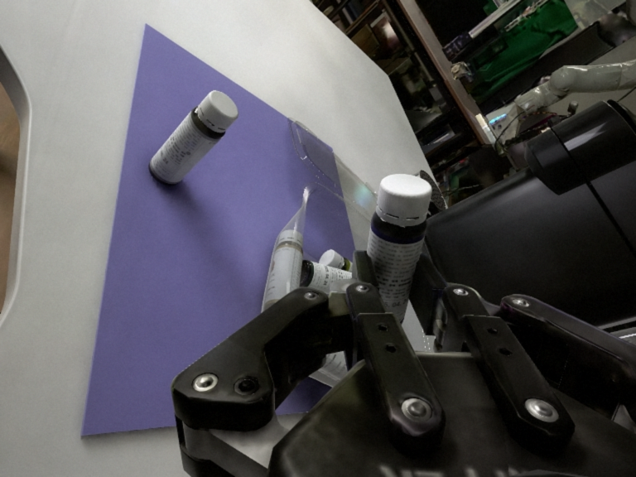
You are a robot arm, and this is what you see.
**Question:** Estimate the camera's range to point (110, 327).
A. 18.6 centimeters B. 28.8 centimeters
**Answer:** A

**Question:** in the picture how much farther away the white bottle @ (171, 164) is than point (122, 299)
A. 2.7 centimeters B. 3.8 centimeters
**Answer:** B

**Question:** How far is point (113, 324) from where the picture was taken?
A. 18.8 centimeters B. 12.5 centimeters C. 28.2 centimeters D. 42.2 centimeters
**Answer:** A

